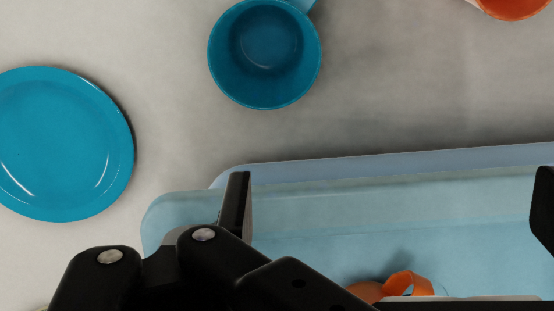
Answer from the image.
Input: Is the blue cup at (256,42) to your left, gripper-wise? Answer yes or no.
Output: yes
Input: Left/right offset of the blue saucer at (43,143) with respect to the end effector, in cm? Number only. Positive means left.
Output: 17.4
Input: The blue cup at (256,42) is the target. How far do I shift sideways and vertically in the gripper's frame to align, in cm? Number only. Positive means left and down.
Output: 4.7, -2.2
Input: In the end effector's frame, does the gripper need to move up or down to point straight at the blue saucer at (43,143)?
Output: down
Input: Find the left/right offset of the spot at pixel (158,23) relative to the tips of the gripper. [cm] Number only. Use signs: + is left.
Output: 10.2
